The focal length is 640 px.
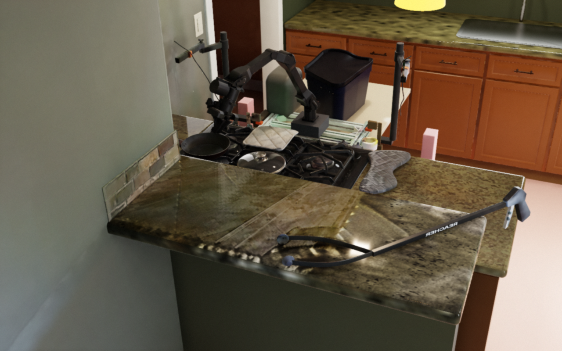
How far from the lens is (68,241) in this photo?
6.123 ft

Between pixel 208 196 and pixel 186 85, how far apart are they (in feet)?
4.336

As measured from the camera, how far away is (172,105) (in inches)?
127.25

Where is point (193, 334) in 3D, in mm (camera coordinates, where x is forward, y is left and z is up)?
(2623, 359, -657)

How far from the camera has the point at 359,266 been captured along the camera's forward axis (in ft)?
5.943

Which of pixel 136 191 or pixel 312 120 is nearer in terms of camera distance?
pixel 136 191

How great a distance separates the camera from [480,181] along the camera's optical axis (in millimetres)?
2506

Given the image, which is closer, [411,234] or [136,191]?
[411,234]

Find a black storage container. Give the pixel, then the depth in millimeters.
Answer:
(336, 70), 3187 millimeters

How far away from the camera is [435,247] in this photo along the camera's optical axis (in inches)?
73.91

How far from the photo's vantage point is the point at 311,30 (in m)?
4.257

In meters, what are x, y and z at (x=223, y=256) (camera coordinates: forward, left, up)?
(1.879, 0.169, -0.238)

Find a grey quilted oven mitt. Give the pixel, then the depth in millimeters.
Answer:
[374, 177], 2505 millimeters

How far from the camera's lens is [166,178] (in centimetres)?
225.4

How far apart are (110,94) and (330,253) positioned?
813 millimetres

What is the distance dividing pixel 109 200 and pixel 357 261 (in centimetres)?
79.8

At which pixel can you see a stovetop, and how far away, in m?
(315, 171), 2.478 m

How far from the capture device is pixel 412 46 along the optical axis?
159.56 inches

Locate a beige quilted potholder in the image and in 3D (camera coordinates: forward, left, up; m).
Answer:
(275, 138), at (2.701, 0.021, 0.155)

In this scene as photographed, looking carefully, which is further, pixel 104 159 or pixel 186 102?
pixel 186 102

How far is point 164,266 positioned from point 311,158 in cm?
71.8
